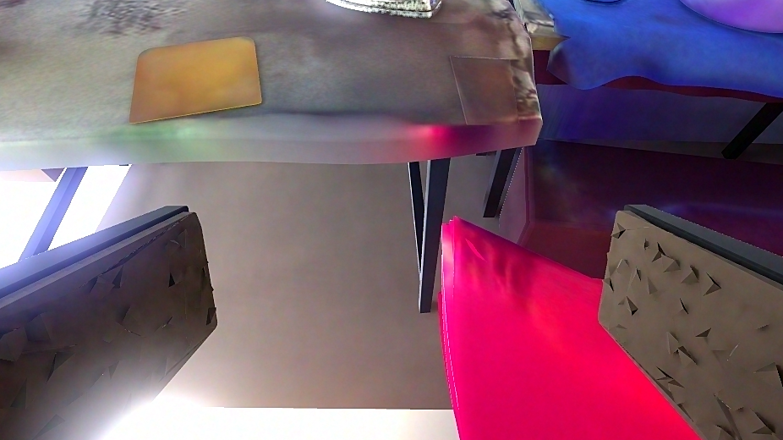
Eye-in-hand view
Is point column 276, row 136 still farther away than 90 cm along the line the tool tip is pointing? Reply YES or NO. NO
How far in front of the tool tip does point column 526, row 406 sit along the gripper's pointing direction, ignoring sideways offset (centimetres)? Roughly 21.7 cm.
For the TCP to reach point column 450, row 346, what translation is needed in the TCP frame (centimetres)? 4.3 cm right, 21.8 cm down and 29.4 cm forward in the gripper frame.
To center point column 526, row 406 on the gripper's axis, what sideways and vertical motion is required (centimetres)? Shift 10.6 cm right and 23.2 cm down.
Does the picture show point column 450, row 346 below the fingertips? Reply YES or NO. YES.
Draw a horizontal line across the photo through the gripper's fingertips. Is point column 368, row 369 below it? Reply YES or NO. YES.
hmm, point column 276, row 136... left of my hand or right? Should be left.
